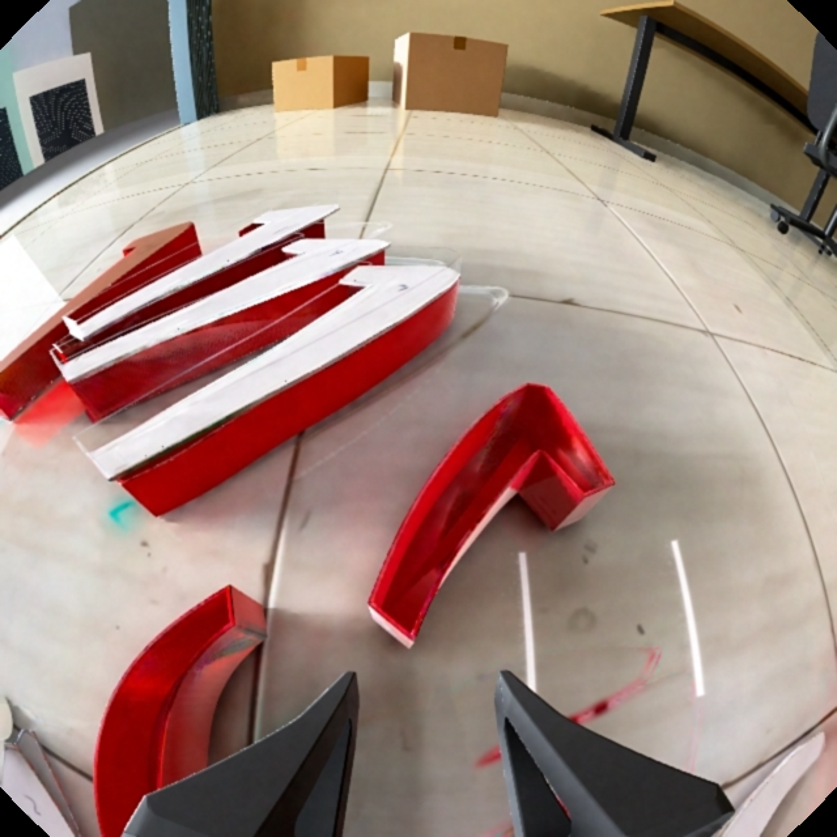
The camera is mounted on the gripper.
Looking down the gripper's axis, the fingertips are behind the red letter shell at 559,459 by 11.7 centimeters.
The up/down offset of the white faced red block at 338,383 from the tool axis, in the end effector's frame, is 8.6 centimeters up.
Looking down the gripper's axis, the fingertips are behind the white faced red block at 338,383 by 13.3 centimeters.
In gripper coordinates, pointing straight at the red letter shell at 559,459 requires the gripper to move up.
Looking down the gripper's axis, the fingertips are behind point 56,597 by 3.8 centimeters.
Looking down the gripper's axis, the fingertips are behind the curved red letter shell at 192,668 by 0.7 centimeters.
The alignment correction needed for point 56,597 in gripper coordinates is 21.5 centimeters left and 2.9 centimeters down.
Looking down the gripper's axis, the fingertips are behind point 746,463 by 13.8 centimeters.
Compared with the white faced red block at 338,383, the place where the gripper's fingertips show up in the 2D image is lower.
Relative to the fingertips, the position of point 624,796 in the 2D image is lower.
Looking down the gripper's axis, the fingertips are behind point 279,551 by 8.3 centimeters.
